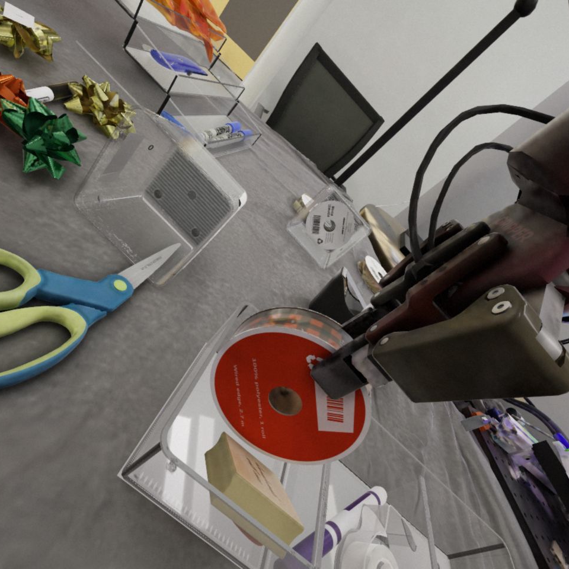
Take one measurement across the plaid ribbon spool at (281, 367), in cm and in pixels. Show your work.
Physical span ~ 10.2 cm
Edges: (259, 311), (321, 464)
Span in the image = sqrt((321 - 259)**2 + (464 - 311)**2) = 165 px
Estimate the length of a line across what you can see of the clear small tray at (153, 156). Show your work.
Physical span ~ 10.3 cm
Edges: (105, 142), (207, 244)
Span in the image = sqrt((207 - 105)**2 + (244 - 142)**2) = 144 px
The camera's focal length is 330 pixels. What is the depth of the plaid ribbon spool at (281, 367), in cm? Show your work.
Depth = focal length * physical span / span in the image = 330 * 10.2 / 165 = 20.4 cm
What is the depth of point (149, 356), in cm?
23.0
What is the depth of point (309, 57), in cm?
133.0
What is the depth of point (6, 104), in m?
0.23
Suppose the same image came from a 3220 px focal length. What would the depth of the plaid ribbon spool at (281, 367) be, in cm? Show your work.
Depth = focal length * physical span / span in the image = 3220 * 10.2 / 165 = 199.1 cm
